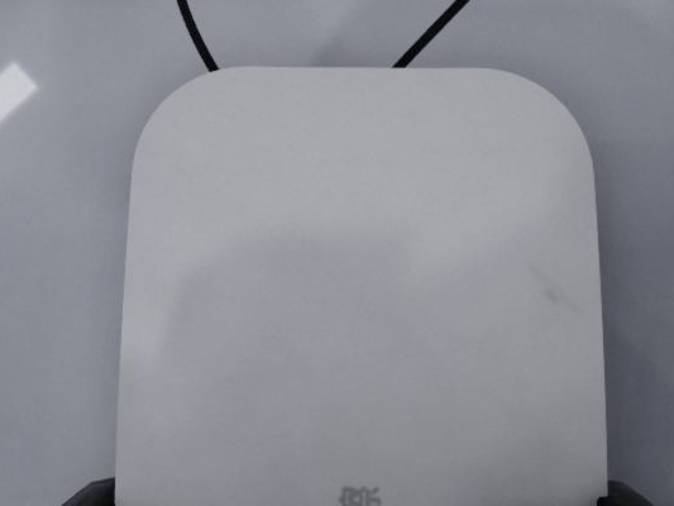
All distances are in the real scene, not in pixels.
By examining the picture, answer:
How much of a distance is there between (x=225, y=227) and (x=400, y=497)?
0.128 ft

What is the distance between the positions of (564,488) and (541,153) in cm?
4.2

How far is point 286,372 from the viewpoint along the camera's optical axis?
102mm

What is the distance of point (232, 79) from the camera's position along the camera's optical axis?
0.113m

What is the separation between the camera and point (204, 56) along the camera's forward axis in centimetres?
16.1

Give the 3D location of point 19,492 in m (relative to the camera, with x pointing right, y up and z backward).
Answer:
(-0.058, -0.044, -0.154)

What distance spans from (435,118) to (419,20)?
0.189 ft

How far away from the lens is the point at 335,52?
6.33 inches

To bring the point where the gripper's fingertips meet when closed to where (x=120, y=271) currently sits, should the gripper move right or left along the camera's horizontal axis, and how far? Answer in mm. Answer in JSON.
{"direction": "left", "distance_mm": 43}

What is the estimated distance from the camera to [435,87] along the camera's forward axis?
0.112 m

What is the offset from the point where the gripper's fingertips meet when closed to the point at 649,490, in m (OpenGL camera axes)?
(0.054, -0.004, -0.040)

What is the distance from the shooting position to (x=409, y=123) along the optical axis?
11.0 centimetres

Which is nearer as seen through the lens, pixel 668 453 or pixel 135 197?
pixel 135 197

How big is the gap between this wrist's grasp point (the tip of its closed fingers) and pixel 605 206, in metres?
0.080

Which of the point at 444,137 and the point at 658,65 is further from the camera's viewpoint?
the point at 658,65

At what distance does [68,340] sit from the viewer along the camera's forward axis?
6.17 inches

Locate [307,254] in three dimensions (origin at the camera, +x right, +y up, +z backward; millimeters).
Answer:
(-4, 0, -105)

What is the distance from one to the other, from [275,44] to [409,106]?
0.058 meters

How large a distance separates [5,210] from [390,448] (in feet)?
0.312

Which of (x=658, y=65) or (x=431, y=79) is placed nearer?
(x=431, y=79)

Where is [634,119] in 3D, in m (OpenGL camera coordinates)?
(0.056, 0.025, -0.159)

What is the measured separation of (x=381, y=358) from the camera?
0.102m

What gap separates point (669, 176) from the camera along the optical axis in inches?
6.24
